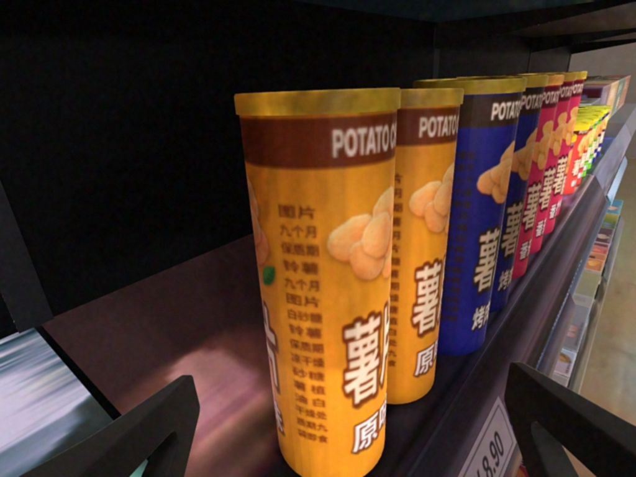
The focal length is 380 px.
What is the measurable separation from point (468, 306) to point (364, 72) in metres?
0.551

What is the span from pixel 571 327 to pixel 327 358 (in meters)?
1.374

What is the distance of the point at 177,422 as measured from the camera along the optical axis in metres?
0.099

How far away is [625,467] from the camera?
6.2cm

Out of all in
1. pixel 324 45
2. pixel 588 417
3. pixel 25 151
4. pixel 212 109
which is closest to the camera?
pixel 588 417

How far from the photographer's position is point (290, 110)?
0.442ft

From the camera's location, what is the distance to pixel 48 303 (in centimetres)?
38.4

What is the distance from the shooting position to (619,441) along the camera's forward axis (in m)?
0.064

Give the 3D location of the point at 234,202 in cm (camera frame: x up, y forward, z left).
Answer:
(5.1, 53.8, 11.9)

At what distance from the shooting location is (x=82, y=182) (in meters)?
0.383

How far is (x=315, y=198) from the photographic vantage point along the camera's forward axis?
0.147 meters

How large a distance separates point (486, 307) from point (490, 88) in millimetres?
166

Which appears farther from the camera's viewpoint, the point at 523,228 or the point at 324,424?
the point at 523,228

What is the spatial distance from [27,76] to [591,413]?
440 millimetres

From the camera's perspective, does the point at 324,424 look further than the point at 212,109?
No

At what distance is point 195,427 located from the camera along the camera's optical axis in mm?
110

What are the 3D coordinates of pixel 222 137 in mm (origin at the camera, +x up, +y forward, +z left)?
(134, 499, 126)
